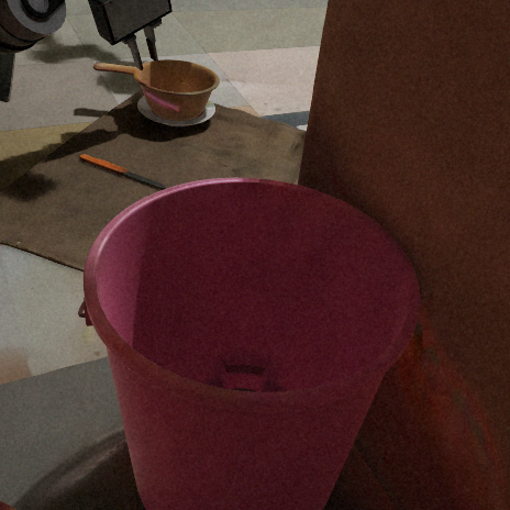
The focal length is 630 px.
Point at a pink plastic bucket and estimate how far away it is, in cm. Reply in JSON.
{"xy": [221, 402], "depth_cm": 47.0}
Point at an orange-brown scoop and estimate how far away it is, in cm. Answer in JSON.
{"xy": [174, 93], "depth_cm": 130.2}
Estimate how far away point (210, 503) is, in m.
0.608
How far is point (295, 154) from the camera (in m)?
1.388
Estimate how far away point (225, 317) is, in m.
0.798
